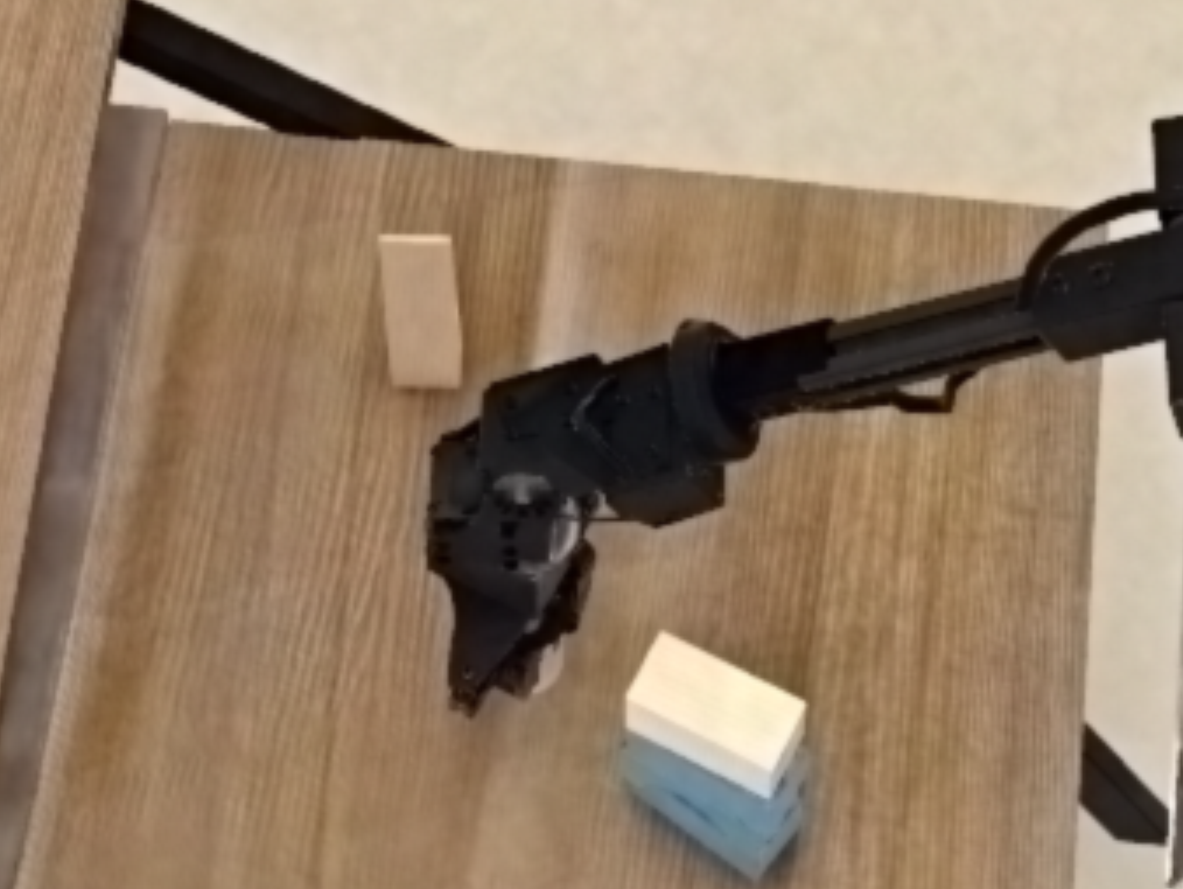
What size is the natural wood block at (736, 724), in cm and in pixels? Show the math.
Actual size ≈ 6.4 cm
Edges: (637, 675), (794, 754)
Size in pixels = √((794 − 637)² + (754 − 675)²) = 176 px
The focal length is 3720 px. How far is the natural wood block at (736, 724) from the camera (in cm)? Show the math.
Depth = focal length × actual size / size in pixels = 3720 × 6.4 / 176 = 135.3 cm
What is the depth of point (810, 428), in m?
1.524
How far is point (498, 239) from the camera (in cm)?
157.0
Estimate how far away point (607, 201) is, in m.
1.578
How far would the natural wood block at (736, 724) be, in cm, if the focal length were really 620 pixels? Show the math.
Depth = focal length × actual size / size in pixels = 620 × 6.4 / 176 = 22.5 cm
